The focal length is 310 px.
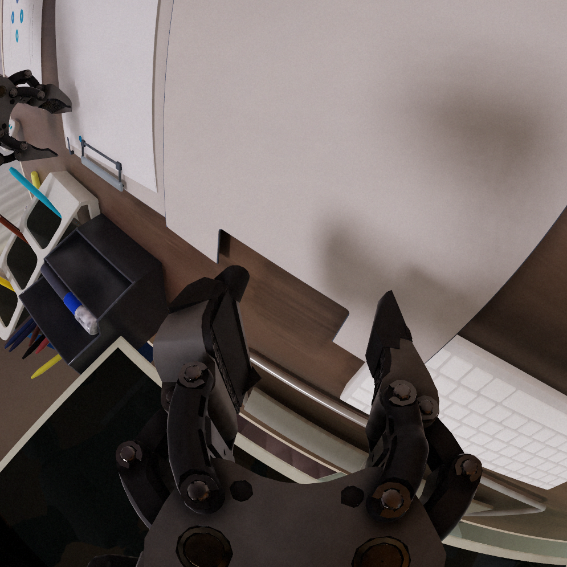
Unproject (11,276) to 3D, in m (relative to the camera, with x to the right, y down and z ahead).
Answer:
(-0.380, 0.003, 0.315)

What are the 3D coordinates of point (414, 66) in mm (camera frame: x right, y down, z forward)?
(51, -84, 92)

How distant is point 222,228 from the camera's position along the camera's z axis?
0.22m

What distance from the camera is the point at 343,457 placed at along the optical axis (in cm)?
38.7

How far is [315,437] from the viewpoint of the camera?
384mm

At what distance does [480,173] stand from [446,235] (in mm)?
34

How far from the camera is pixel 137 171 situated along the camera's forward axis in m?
0.25

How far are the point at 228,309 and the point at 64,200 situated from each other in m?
0.37

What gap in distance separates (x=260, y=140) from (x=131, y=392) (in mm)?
275

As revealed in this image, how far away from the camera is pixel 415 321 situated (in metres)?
0.17

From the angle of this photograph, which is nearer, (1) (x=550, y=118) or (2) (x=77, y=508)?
(1) (x=550, y=118)

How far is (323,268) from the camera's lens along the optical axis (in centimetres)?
18.6

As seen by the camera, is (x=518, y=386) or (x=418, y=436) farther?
(x=518, y=386)

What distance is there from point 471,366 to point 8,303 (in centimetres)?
59.0

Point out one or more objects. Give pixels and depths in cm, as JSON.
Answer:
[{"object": "printed paper sheet", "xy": [23, 46], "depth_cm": 25.8}, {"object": "white papers", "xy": [93, 73], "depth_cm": 20.7}]

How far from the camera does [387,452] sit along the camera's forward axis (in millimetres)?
67

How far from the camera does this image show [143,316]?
361mm

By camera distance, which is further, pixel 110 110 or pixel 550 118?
pixel 110 110
